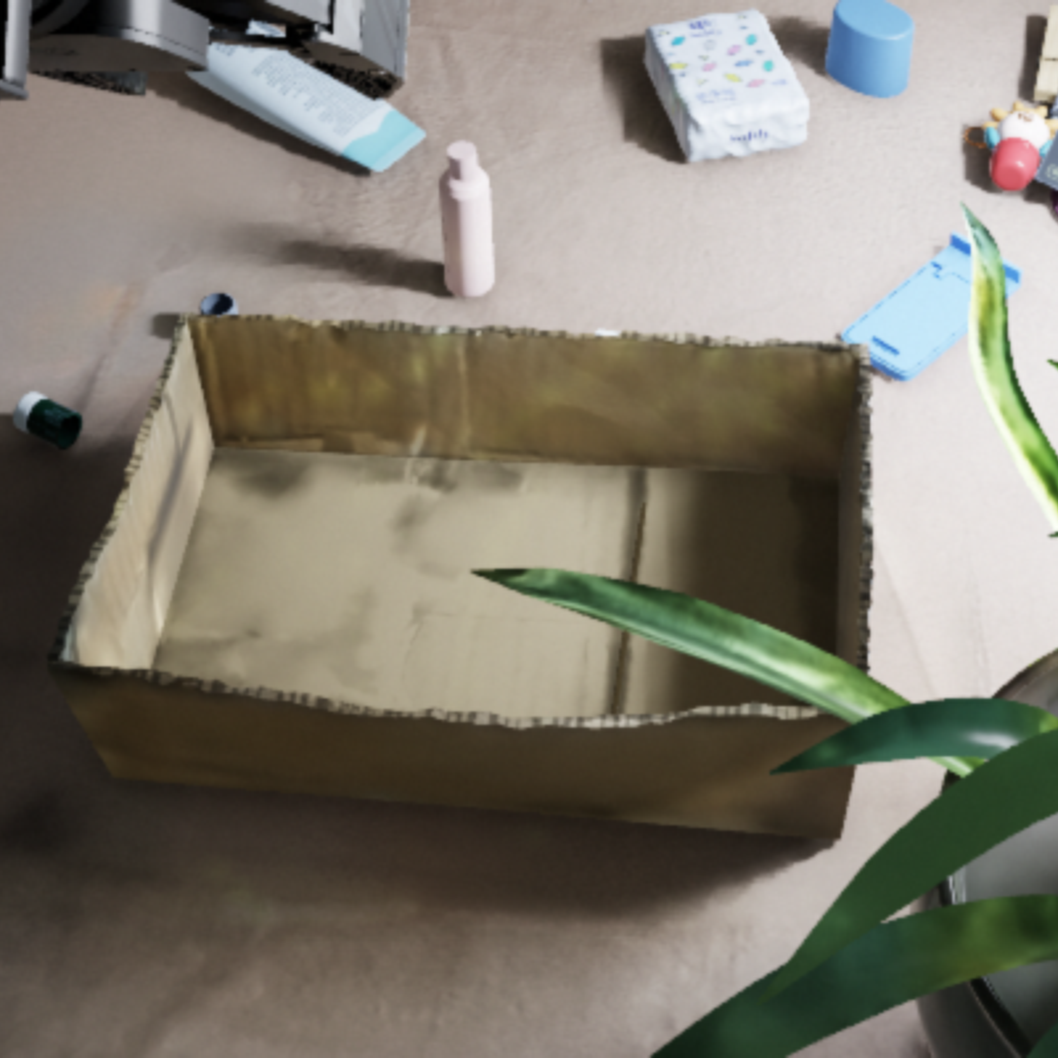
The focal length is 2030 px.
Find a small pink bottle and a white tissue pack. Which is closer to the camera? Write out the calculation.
Small pink bottle: pixel (472, 199), depth ~ 81.9 cm
White tissue pack: pixel (715, 75), depth ~ 91.5 cm
Comparison: 81.9 < 91.5
Answer: small pink bottle
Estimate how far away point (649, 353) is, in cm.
75.0
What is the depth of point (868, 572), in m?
0.665
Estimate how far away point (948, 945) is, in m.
0.428
